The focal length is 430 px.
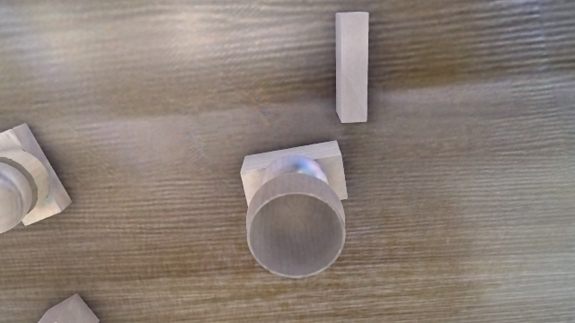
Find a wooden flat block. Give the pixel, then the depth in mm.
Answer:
(358,56), 234 mm

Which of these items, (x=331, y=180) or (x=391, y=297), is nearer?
(x=331, y=180)

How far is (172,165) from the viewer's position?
28.7cm

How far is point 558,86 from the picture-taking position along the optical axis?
0.885ft

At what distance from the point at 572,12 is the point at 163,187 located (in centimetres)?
27.9

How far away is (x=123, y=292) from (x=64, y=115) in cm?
13.7

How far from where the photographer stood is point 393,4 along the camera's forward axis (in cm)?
25.3

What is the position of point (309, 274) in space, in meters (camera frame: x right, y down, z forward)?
(0.011, 0.055, 0.210)

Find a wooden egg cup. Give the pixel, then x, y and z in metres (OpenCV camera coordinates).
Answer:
(282, 242), at (-0.003, 0.043, 0.227)

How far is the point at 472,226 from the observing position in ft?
0.99

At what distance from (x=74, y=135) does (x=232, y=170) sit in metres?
0.10

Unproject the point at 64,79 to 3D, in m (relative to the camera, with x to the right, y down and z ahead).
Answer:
(-0.140, -0.051, 0.267)

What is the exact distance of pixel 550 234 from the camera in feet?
1.00

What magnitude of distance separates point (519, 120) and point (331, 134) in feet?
0.40

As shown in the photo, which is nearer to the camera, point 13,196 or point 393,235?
point 13,196

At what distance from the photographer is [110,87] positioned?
26.9cm

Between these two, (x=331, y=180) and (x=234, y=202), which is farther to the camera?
(x=234, y=202)

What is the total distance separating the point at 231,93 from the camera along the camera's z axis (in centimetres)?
27.1

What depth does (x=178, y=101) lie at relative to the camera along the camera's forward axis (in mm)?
272
